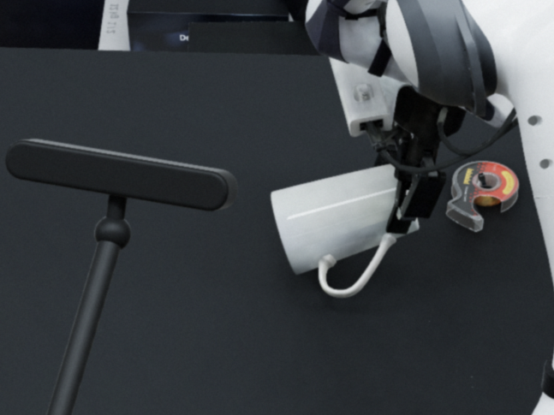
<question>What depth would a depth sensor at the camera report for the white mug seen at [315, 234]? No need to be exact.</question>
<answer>7 ft</answer>
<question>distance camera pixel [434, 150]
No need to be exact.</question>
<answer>7 ft</answer>
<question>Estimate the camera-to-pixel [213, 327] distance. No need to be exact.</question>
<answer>8 ft</answer>
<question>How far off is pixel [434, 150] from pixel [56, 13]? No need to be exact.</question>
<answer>3 ft</answer>
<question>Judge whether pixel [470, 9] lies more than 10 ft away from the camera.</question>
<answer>no</answer>
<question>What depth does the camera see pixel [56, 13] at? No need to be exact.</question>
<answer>10 ft</answer>
